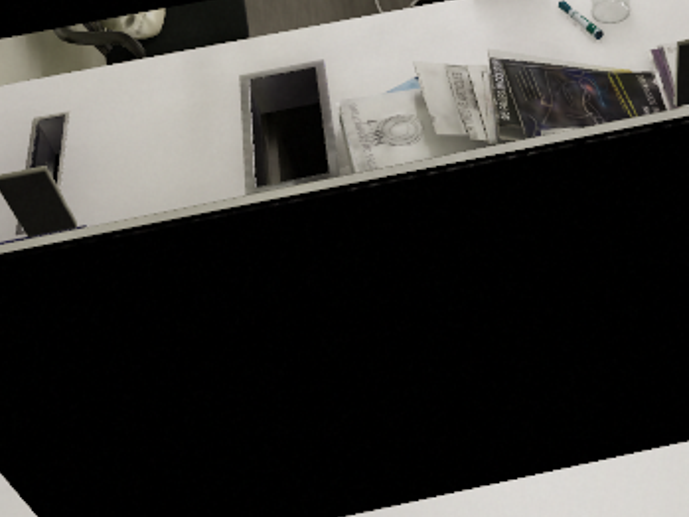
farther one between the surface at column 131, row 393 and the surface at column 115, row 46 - the surface at column 115, row 46
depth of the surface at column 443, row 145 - 1.80m
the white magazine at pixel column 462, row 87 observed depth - 1.85m
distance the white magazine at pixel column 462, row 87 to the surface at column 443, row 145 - 0.12m
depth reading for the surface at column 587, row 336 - 2.04m
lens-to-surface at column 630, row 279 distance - 1.93m
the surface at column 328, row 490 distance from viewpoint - 2.33m
